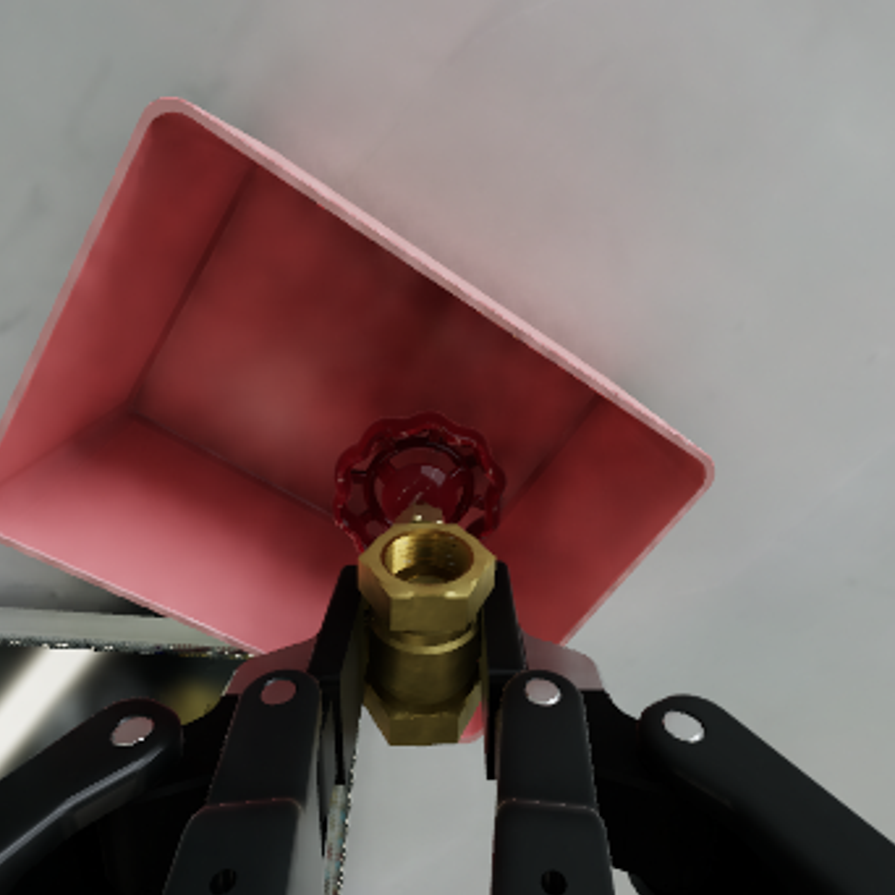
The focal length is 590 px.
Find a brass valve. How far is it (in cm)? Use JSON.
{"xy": [430, 561], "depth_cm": 12.3}
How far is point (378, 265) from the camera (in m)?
0.18
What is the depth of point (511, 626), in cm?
10.5
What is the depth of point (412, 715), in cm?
11.2
